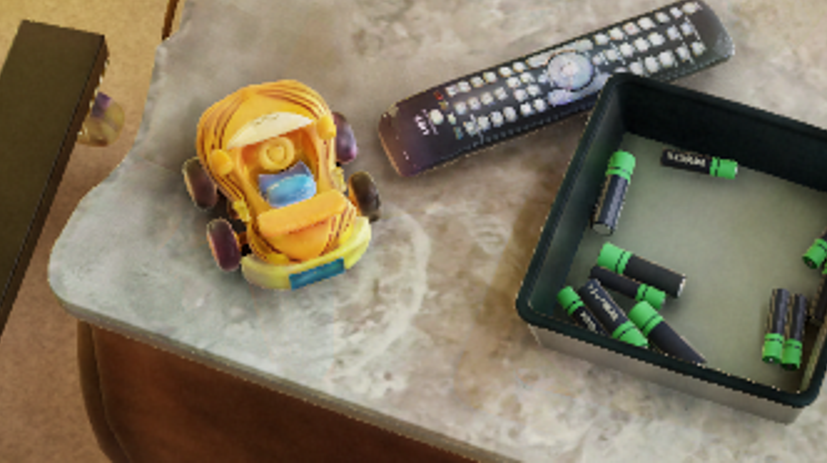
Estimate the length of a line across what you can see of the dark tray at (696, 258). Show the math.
True span: about 17.1 cm
Endpoints: (656, 382), (747, 104)
Span in the image = sqrt((747 - 656)^2 + (382 - 104)^2) = 293 px
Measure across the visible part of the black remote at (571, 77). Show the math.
True span: about 21.3 cm
Endpoints: (383, 145), (722, 24)
Span in the image = sqrt((722 - 383)^2 + (145 - 24)^2) = 360 px
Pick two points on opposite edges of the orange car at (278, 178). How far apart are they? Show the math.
True span: about 12.1 cm
Endpoints: (244, 87), (318, 283)
Span in the image = sqrt((318 - 244)^2 + (283 - 87)^2) = 210 px
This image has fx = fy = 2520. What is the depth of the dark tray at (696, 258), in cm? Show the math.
Distance = focal length * true span / span in the image = 2520 * 17.1 / 293 = 147.1 cm
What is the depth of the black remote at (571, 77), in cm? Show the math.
Distance = focal length * true span / span in the image = 2520 * 21.3 / 360 = 149.1 cm
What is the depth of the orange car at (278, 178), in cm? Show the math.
Distance = focal length * true span / span in the image = 2520 * 12.1 / 210 = 145.2 cm
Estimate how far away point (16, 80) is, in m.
2.01
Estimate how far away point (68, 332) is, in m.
2.04
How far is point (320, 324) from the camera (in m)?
1.41
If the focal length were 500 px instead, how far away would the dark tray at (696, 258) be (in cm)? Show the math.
Distance = focal length * true span / span in the image = 500 * 17.1 / 293 = 29.2 cm
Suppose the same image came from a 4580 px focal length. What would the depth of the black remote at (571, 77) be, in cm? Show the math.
Distance = focal length * true span / span in the image = 4580 * 21.3 / 360 = 271.0 cm
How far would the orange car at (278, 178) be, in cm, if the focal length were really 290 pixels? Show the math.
Distance = focal length * true span / span in the image = 290 * 12.1 / 210 = 16.7 cm
